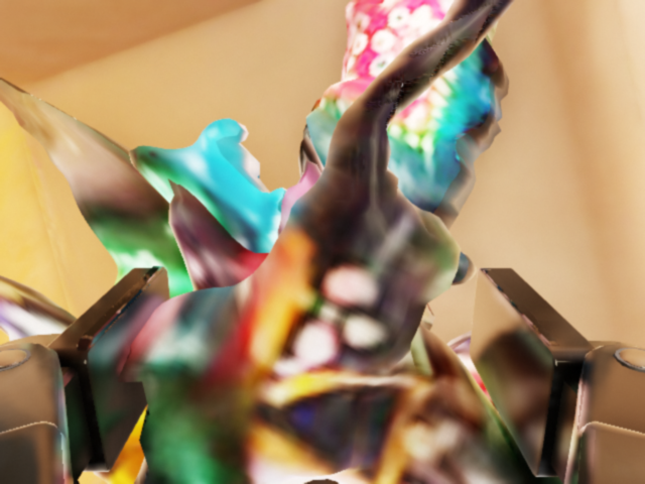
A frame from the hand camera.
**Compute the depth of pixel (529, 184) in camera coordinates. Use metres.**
0.157 m

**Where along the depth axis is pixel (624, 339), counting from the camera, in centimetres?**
15.5 cm

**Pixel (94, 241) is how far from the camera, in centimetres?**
20.2 cm

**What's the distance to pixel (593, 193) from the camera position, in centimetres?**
15.3 cm

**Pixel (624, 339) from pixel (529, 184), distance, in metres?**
0.056 m

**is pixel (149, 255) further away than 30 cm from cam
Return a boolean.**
False

